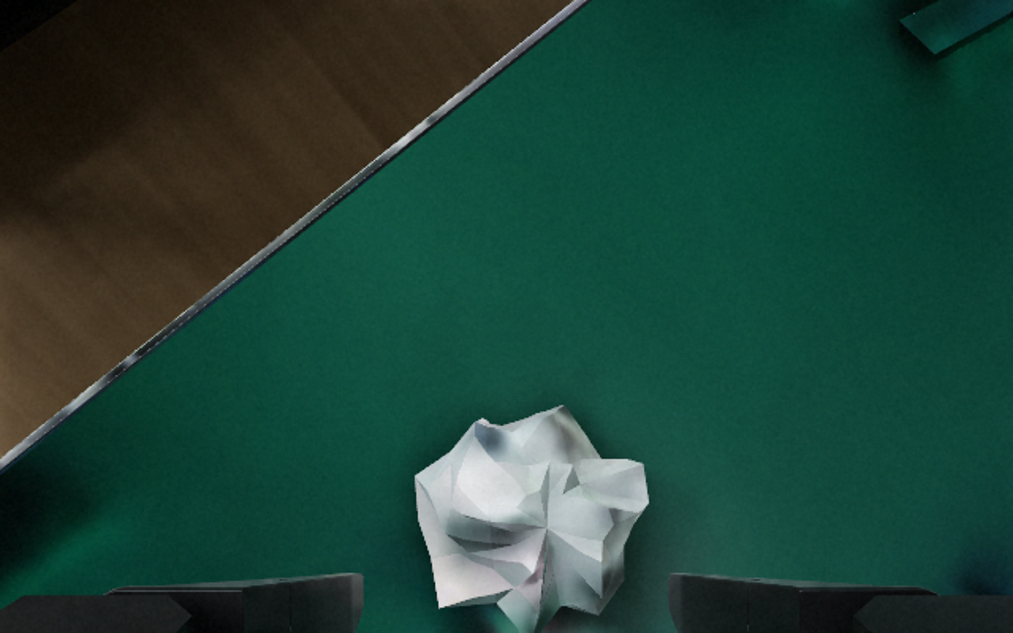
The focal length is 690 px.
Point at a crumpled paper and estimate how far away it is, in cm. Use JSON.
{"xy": [540, 548], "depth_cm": 24.0}
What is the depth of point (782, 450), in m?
0.31
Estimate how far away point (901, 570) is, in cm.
33.3
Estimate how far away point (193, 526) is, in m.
0.25
